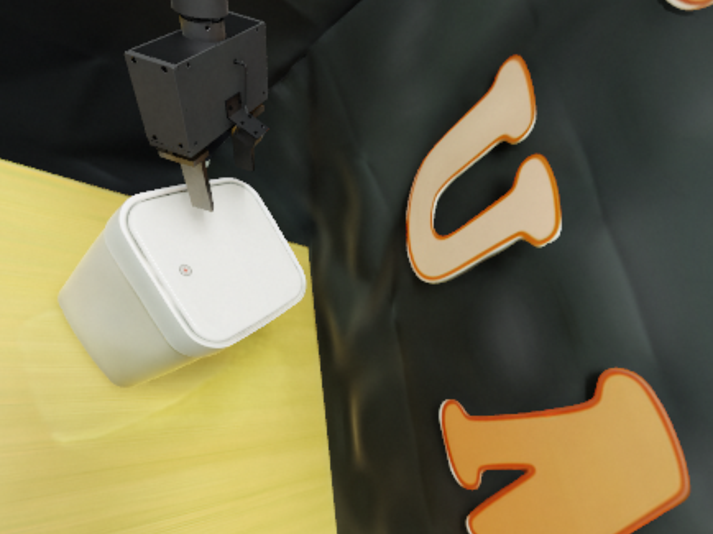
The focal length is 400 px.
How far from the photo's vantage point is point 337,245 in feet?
3.360

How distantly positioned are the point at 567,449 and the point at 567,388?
0.223 ft

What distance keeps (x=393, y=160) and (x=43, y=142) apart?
893 mm

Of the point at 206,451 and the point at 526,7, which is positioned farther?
the point at 206,451

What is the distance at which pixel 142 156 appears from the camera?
117.8cm

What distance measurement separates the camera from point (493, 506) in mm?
508

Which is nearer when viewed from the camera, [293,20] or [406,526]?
[406,526]

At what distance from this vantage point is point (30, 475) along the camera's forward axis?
583mm

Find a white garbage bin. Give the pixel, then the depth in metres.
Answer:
(125,301), 0.552 metres

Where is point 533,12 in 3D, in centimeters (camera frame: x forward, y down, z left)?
(62.7, -40.5, -28.7)

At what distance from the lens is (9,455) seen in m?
0.578

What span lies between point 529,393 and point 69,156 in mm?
1246

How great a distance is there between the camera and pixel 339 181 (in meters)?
0.969

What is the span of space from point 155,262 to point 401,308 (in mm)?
395

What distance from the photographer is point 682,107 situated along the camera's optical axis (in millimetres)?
418

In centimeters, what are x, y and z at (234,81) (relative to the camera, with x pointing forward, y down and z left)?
(42.8, -18.8, 12.0)

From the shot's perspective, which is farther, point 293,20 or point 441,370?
point 293,20

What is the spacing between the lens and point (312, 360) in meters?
0.989
